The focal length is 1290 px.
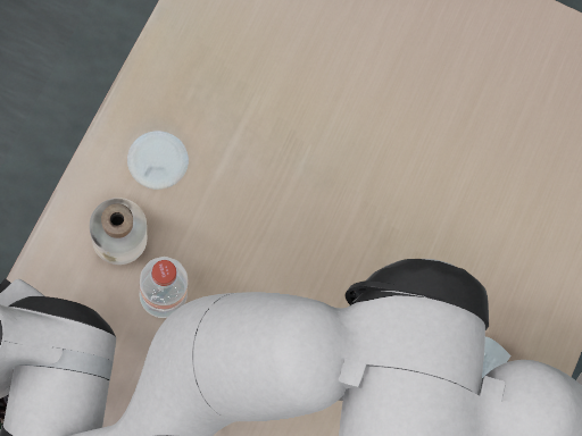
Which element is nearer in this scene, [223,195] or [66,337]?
[66,337]

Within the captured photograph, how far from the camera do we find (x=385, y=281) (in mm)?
1061

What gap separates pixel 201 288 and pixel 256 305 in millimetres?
597

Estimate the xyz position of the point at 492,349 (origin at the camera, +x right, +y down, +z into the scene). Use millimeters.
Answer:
(255, 166, 1626)

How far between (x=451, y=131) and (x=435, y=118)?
0.027 meters

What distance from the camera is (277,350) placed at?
1.014 m

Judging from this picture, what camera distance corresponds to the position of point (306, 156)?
5.575 feet

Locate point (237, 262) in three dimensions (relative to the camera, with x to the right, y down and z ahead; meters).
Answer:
(-0.069, 0.058, 1.656)

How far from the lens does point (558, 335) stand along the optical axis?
1.677 meters

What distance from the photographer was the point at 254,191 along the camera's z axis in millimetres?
1681

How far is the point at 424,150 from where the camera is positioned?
1718 millimetres

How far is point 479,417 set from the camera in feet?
3.414

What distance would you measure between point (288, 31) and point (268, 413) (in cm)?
80.4

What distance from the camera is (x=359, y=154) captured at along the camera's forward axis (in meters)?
1.707

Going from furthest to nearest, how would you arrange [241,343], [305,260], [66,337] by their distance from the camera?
[305,260] → [66,337] → [241,343]

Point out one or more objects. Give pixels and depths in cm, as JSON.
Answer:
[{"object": "white round disc", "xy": [144, 156], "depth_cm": 167.4}]

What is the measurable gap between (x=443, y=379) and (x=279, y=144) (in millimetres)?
727

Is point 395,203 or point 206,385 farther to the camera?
point 395,203
